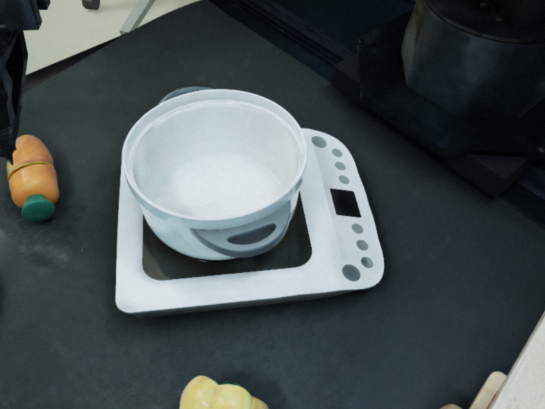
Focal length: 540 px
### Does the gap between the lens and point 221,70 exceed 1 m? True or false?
False.

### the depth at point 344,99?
0.516 m.

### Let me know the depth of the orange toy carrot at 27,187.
0.402 m.

